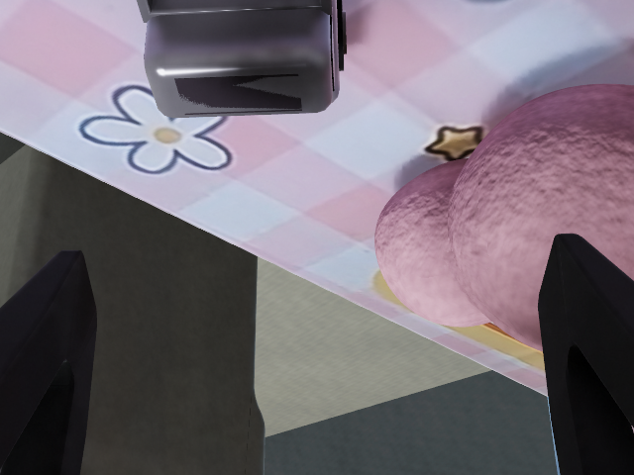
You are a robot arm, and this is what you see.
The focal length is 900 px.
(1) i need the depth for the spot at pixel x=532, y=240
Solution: 0.185 m
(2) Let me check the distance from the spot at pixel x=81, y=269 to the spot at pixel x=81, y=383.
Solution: 0.015 m
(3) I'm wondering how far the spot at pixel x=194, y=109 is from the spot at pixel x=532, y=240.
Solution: 0.074 m
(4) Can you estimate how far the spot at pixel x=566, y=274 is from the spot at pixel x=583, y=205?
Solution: 0.070 m
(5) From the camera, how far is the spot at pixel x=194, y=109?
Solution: 0.159 m
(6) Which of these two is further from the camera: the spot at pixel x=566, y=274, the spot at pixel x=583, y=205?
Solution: the spot at pixel x=583, y=205
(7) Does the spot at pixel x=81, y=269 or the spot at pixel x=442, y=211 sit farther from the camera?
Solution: the spot at pixel x=442, y=211
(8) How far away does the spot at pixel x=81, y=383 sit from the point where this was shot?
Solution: 0.120 m
